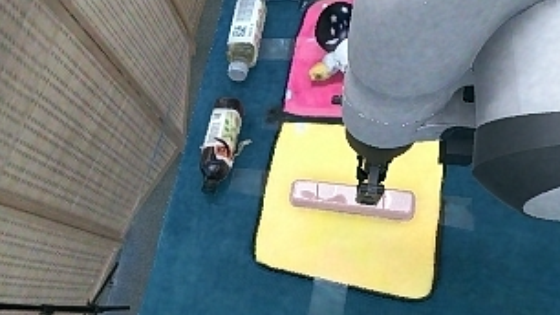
Relative to the camera, the surface at x=189, y=30 sits at a depth of 1.72 metres.
From the viewpoint of this photo, the surface at x=443, y=13 is 0.22 metres away.
The distance from the camera to the pink case near x=399, y=206 is 0.59 metres.
Of the two, the clear bottle near x=247, y=21 and the yellow mat near x=399, y=246, the one nearest the camera is the yellow mat.
The surface at x=427, y=262 lies at roughly 0.57 metres from the camera.
